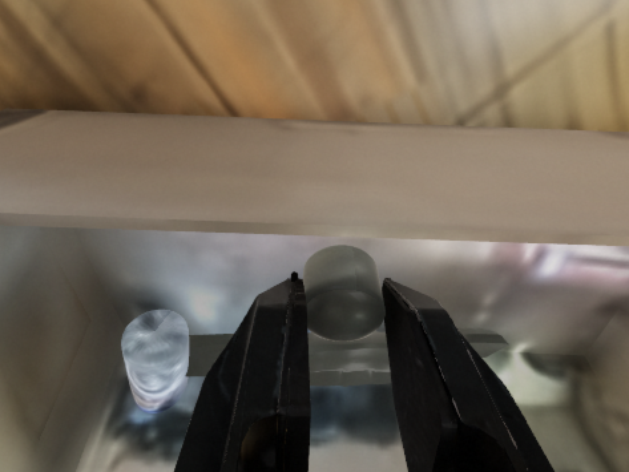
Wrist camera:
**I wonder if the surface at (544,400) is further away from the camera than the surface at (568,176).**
yes

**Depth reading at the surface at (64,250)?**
11 cm

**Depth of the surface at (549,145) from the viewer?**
9 cm

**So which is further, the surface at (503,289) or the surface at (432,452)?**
the surface at (503,289)

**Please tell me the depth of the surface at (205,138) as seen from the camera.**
8 cm

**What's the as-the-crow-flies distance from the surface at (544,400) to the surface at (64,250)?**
18 cm

